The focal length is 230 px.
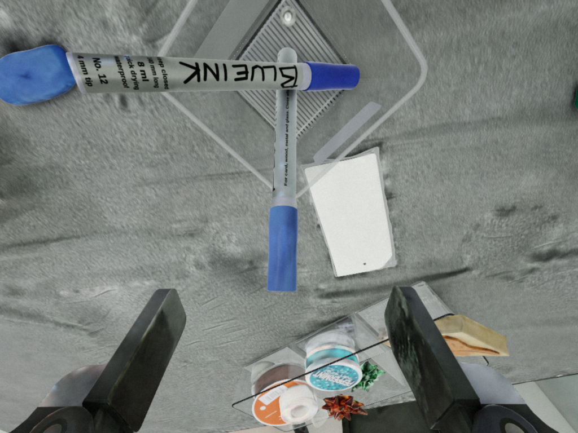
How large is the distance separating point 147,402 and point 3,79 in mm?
250

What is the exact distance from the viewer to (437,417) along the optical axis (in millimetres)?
65

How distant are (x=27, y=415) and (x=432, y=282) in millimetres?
833

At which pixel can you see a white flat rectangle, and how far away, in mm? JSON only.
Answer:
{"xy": [354, 216], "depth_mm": 236}

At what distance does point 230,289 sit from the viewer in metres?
0.303

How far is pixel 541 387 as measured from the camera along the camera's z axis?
48.74 inches

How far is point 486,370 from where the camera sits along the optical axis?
0.216 feet

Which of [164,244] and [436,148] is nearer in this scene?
[436,148]

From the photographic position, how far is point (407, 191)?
23.7 cm

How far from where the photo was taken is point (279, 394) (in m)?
0.346

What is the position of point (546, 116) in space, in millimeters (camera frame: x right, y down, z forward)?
(220, -86, 200)

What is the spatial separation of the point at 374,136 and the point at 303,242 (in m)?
0.131

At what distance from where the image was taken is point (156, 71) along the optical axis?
0.334 ft

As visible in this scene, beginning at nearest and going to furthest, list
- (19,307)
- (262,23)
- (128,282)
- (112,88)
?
(112,88) < (262,23) < (128,282) < (19,307)

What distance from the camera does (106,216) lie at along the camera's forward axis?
0.248 meters

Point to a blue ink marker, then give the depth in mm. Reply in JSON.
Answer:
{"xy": [208, 72], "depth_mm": 113}

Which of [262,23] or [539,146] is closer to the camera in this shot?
[262,23]

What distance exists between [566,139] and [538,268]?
167mm

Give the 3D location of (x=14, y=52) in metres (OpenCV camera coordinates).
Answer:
(-0.197, -0.118, 0.168)
